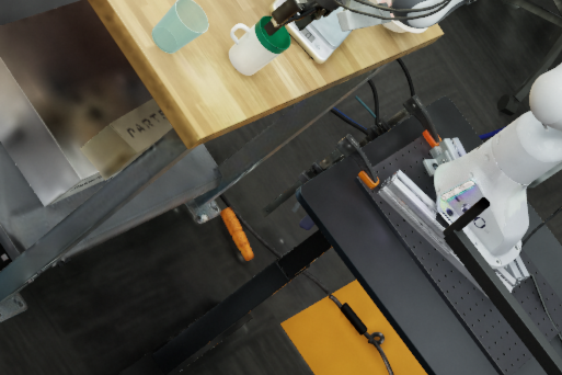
1. Please, the length of the teal cup at <175, 24>?
Options: 0.2 ft | 0.6 ft | 0.3 ft | 0.1 ft
0.3 ft
2. To grasp the teal cup at <175, 24>, what opening width is needed, in feet?
0.2 ft
3. Please tell me the depth of the teal cup at <175, 24> as seen from the camera.
Options: 51.4 ft | 13.6 ft | 26.5 ft | 99.7 ft
13.6 ft
